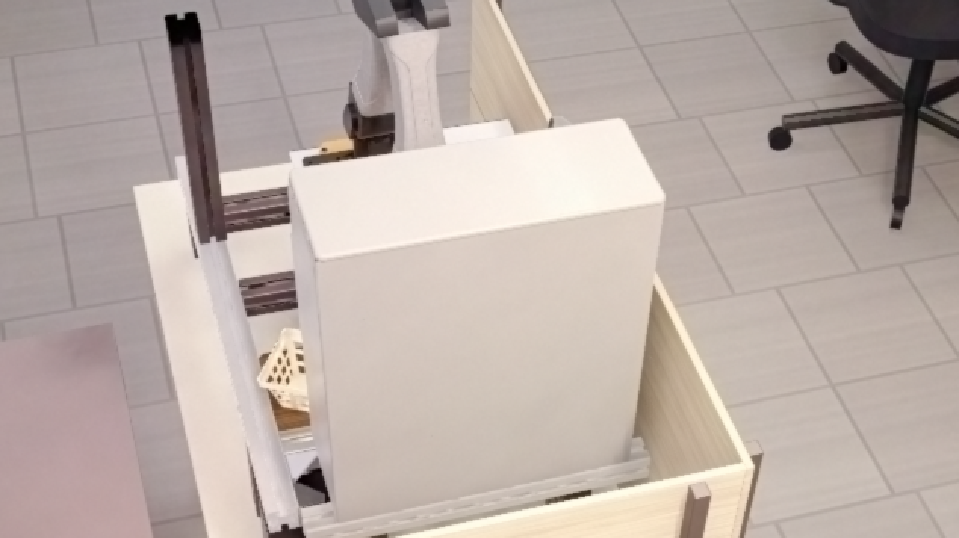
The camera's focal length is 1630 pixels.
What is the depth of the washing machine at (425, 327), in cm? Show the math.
Real span ≈ 39.5 cm
Edge pixels: (302, 347), (651, 293)
Span in pixels = √((651 - 302)² + (347 - 293)²) = 353 px
Depth = focal length · real span / span in pixels = 1630 · 39.5 / 353 = 182.4 cm
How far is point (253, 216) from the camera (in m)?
2.333
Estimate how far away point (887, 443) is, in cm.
331.7
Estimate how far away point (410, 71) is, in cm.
194.0
